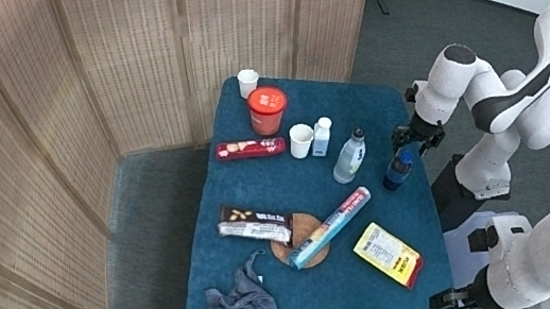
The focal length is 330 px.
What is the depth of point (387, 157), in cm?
103.2
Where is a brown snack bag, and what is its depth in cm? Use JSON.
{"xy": [279, 229], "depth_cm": 80.7}
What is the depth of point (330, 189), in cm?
93.7
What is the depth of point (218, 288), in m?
0.711
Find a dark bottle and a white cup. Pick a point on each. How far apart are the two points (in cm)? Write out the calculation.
Dark bottle: at (395, 169), depth: about 87.3 cm
White cup: at (299, 135), depth: about 101.2 cm
Gap in the image plane: about 27.6 cm
Depth gap = 101.2 - 87.3 = 13.9 cm
Distance = sqrt(gap in the image plane^2 + depth gap^2) = sqrt(27.6^2 + 13.9^2) = 30.9 cm
